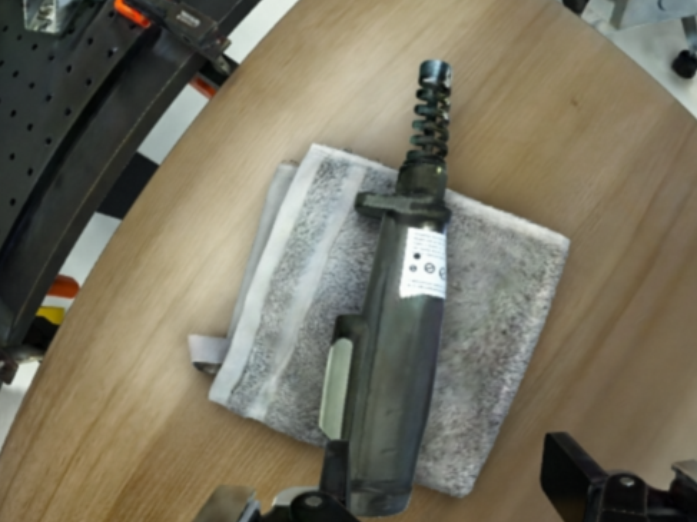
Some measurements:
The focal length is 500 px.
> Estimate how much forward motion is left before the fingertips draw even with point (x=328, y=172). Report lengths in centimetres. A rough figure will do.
Along the tool axis, point (x=328, y=172) sits beyond the tool tip by 14cm.
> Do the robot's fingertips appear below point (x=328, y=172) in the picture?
Yes.
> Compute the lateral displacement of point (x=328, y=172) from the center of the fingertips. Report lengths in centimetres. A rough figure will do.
The left/right displacement of point (x=328, y=172) relative to the tool tip is 5cm to the left.
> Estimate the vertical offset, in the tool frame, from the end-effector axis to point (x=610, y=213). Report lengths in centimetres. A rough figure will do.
In the end effector frame, the vertical misalignment between the approach axis and point (x=610, y=213) is 9cm up.
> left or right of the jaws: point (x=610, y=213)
To grasp point (x=610, y=213), the jaws have to slide right.
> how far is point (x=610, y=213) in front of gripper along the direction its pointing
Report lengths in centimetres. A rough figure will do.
Measured along the approach axis, the fingertips are short of point (x=610, y=213) by 16cm.
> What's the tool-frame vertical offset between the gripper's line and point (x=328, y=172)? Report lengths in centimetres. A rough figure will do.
To bring the jaws onto point (x=328, y=172) vertically in the wrist view, the gripper should travel 11cm up.
